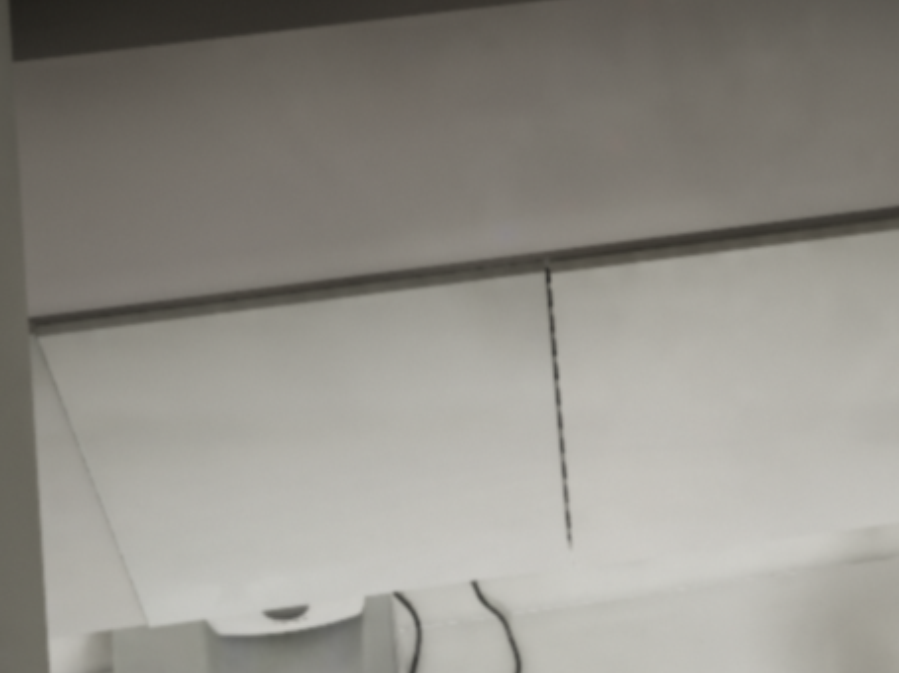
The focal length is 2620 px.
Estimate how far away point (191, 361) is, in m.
3.16
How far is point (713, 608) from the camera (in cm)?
447.4
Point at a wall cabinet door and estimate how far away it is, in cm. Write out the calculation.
Pixel: (280, 436)
Endpoints: (91, 476), (558, 416)
Size in pixels = √((558 - 91)² + (476 - 416)²) = 471 px
Actual size ≈ 59.6 cm
Distance from the camera = focal length × actual size / size in pixels = 2620 × 59.6 / 471 = 331.5 cm
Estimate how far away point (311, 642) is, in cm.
412.1
